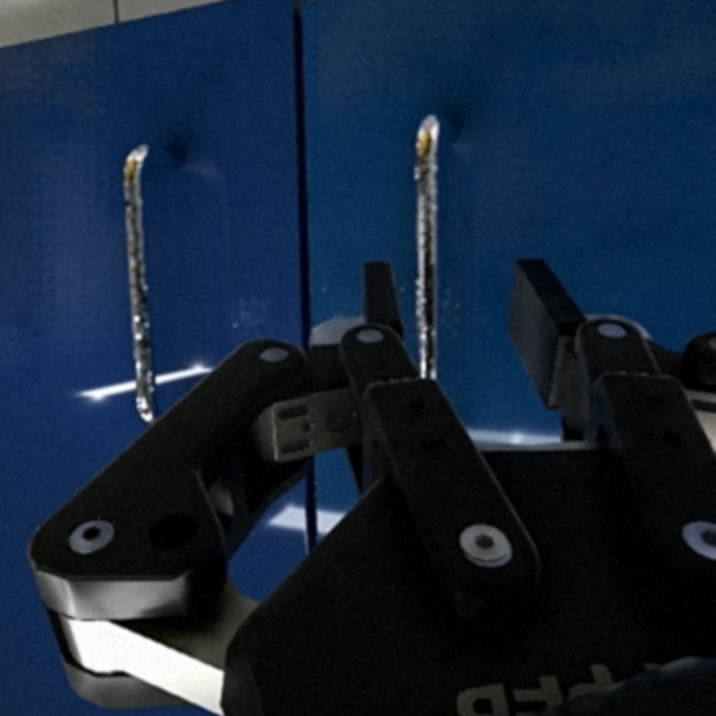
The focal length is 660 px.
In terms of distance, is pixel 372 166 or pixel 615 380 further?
pixel 372 166

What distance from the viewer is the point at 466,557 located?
0.240ft

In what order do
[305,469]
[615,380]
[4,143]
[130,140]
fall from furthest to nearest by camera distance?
[4,143] → [130,140] → [305,469] → [615,380]

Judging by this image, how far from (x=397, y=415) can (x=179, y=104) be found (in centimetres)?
20.1

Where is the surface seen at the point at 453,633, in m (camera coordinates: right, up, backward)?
(0.010, -0.029, -0.072)

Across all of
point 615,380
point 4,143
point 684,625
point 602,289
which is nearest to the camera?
point 684,625

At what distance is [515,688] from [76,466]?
0.890ft

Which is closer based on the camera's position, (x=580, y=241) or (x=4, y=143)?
(x=580, y=241)

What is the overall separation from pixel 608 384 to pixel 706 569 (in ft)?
0.119

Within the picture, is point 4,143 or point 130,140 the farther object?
point 4,143

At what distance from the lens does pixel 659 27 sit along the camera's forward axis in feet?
0.610

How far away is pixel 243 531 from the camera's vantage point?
0.372 feet

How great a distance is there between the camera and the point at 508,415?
0.719 feet

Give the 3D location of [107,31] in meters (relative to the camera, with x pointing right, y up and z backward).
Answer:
(-0.101, 0.132, -0.256)

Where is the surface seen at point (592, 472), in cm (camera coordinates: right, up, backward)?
(3.3, -1.6, -9.5)

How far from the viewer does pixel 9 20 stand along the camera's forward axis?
2.441 feet

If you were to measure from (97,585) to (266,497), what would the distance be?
45mm

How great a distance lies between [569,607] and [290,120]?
19.9cm

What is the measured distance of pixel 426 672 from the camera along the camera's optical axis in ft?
0.224

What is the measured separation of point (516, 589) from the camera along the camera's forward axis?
7.1 cm

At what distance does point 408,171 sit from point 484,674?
0.585 ft

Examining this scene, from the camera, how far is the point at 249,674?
69 millimetres

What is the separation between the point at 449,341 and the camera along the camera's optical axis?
22.3 cm
